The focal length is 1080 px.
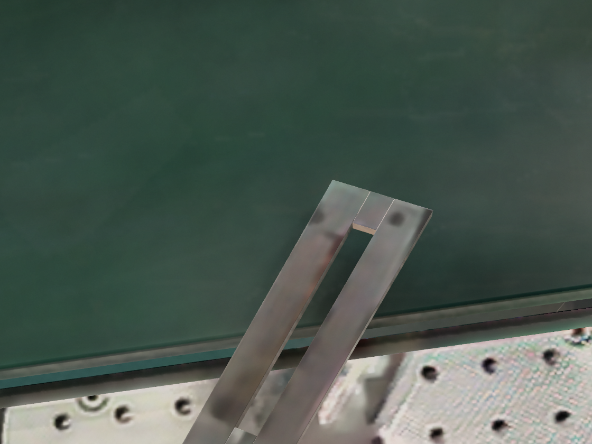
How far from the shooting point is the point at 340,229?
0.41 m

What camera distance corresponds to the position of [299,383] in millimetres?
396

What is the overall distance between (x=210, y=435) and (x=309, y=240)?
3.21 inches

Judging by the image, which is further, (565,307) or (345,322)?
(565,307)

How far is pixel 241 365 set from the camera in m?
0.40

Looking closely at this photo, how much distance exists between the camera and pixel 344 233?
16.14 inches

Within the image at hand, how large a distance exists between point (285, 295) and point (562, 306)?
676 millimetres

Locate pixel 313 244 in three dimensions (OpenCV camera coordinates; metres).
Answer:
(0.007, 0.009, 0.410)

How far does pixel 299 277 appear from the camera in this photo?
40.7 cm

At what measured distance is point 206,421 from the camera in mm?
394

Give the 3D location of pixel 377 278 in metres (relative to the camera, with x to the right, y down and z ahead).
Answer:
(0.031, 0.021, 0.404)

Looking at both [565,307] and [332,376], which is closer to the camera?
[332,376]

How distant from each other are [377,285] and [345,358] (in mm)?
30

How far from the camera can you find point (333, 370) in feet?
1.30

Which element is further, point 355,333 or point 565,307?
point 565,307

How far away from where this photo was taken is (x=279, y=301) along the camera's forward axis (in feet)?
1.33

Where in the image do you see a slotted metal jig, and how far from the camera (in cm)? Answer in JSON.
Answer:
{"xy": [394, 245], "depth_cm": 40.7}

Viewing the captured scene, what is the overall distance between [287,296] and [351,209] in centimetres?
4.2
